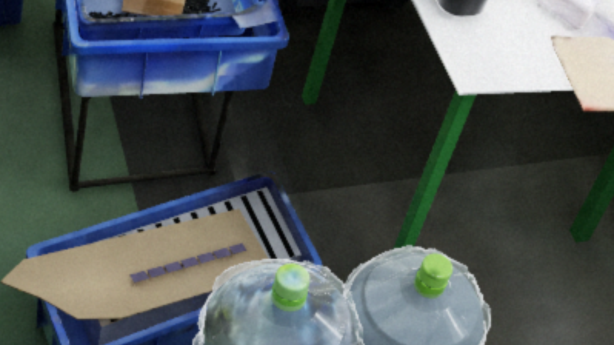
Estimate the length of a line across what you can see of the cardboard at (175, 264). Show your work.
Real span ≈ 46.6 cm
Edge pixels: (38, 297), (259, 244)
Span in the image = √((259 - 38)² + (297 - 244)²) = 227 px
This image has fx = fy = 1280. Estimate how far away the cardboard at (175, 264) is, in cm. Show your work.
Depth = focal length · real span / span in the image = 1280 · 46.6 / 227 = 262.8 cm
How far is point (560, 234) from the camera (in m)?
3.170
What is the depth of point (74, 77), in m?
2.619
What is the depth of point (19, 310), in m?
2.607
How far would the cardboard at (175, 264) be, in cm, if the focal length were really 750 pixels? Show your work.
Depth = focal length · real span / span in the image = 750 · 46.6 / 227 = 154.0 cm
